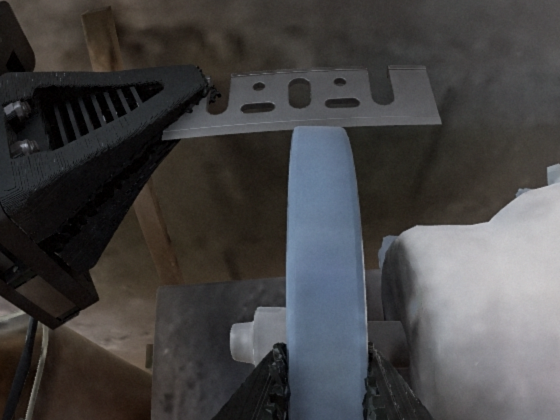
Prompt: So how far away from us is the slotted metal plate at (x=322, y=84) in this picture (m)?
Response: Roughly 0.159 m.

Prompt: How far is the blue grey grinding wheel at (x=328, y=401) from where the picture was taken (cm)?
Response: That's 7.8 cm.

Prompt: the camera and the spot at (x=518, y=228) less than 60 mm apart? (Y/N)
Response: N

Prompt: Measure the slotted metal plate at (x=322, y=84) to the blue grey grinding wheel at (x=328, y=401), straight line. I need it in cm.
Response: I'd say 11.2 cm.

